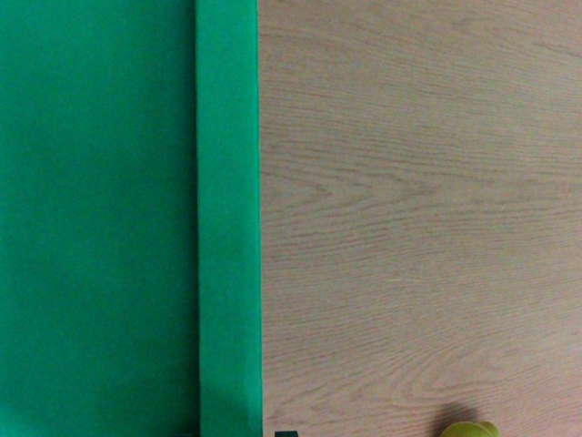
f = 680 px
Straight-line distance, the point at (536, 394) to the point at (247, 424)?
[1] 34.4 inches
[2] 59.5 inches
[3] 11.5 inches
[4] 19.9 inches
1
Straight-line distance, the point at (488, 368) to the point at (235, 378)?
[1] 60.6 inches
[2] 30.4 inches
2
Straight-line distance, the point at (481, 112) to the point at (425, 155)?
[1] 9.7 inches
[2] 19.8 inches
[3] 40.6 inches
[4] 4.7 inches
4
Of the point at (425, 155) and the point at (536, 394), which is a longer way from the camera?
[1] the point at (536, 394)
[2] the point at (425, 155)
1
